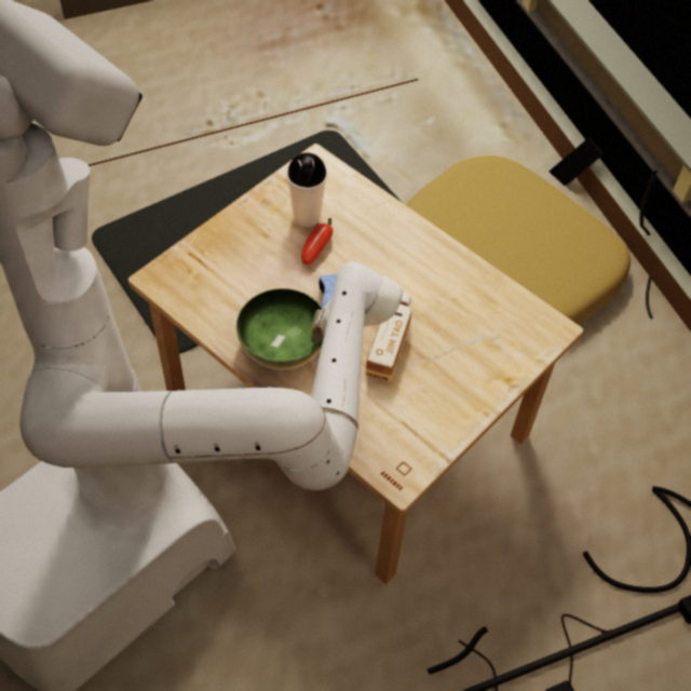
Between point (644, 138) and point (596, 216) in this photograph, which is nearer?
point (644, 138)

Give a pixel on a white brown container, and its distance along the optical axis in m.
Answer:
(383, 362), 2.083 m

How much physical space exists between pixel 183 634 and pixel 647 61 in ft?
6.24

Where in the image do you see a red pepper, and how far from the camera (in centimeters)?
[308,252], 227.6 centimeters

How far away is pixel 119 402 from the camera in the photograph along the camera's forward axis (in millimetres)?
1595

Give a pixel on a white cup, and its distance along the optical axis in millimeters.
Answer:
(302, 214), 2325 millimeters

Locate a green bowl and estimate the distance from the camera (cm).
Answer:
(272, 334), 217.0 cm

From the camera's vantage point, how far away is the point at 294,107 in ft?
10.70

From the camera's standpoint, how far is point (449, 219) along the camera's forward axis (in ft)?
9.39

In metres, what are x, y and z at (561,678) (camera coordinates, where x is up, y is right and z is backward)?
(-0.728, 0.473, -2.252)

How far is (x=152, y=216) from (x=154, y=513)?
112.7cm

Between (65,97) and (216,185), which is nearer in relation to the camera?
(65,97)

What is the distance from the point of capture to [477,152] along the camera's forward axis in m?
3.17

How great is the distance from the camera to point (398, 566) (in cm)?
238.9

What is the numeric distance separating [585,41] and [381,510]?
4.644 ft

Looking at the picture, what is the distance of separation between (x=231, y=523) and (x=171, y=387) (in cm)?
39.1

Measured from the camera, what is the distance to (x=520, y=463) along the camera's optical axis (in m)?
2.55

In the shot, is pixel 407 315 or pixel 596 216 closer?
pixel 407 315

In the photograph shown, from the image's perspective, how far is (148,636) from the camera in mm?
2276

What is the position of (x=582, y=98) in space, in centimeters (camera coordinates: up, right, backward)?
(72.8, 70.0, -304.2)

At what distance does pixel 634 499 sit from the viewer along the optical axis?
250.8 cm
